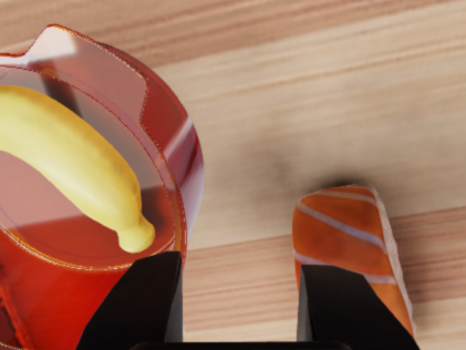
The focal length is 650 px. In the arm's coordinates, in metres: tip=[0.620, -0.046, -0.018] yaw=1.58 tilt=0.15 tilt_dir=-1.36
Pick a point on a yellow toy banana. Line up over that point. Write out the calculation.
Yellow toy banana: at (107, 198)
Where the gripper would land: (273, 197)
Gap right in the picture: about -0.044 m
Gap up in the picture: about 0.006 m
Picture right, in the arm's axes = (cos(yaw), sin(yaw)) = (cos(1.58), sin(1.58)) = (-0.009, 1.000)
Picture up, in the arm's axes = (-sin(yaw), cos(yaw)) = (-1.000, -0.009)
Move = gap right * picture right + gap up * picture up = -0.044 * (-0.009, 1.000) + 0.006 * (-1.000, -0.009) = (-0.006, -0.044) m
Goal = tip + move = (0.620, -0.046) + (-0.006, -0.044) = (0.614, -0.090) m
Length of the move = sqrt((-0.006)^2 + (-0.044)^2) = 0.044 m
Lined up before moving (within 0.02 m)? 0.044 >= 0.02, so no
